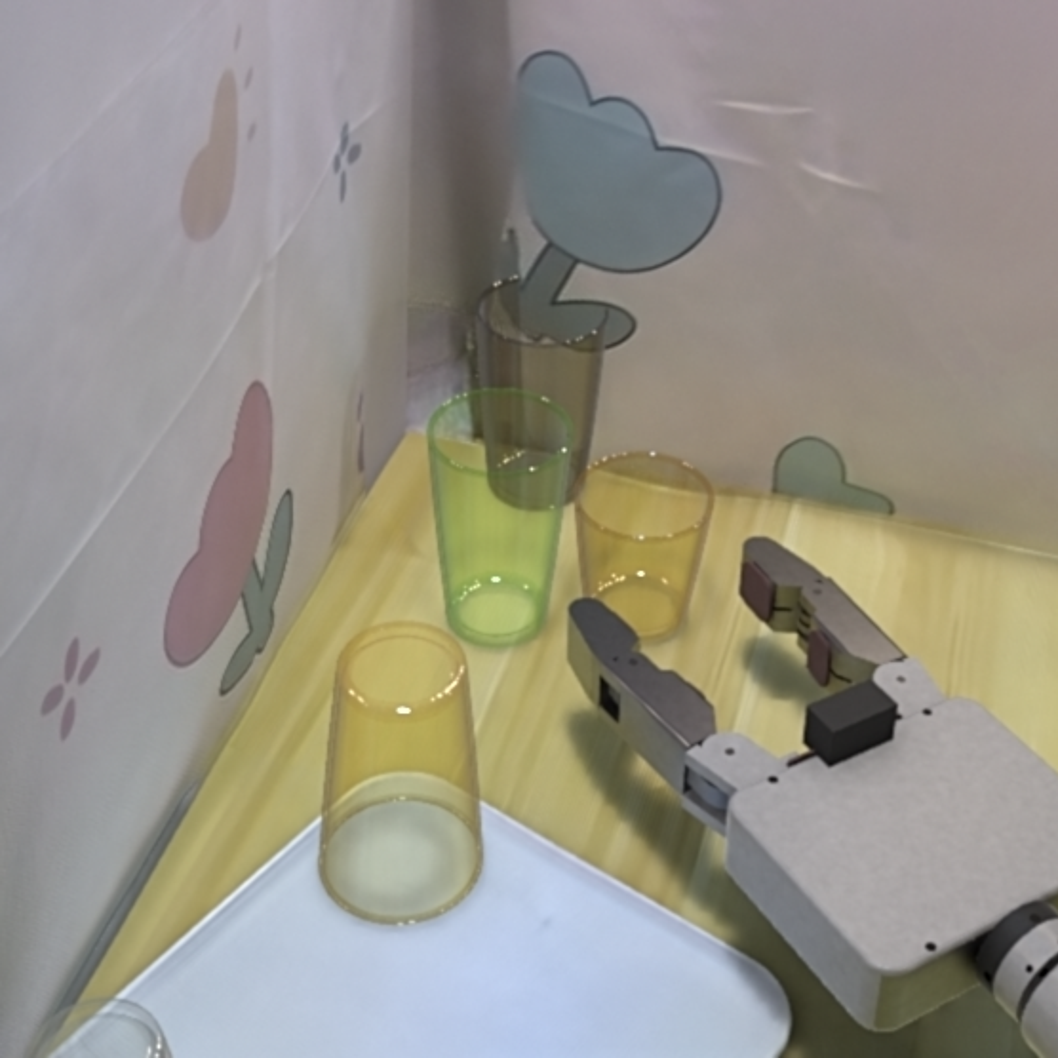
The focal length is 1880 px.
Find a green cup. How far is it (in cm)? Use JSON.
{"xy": [514, 489], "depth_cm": 102.7}
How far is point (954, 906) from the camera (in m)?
0.837
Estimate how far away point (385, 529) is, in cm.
118.6
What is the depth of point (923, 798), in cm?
89.5
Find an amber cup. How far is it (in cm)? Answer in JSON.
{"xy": [661, 512], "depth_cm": 114.2}
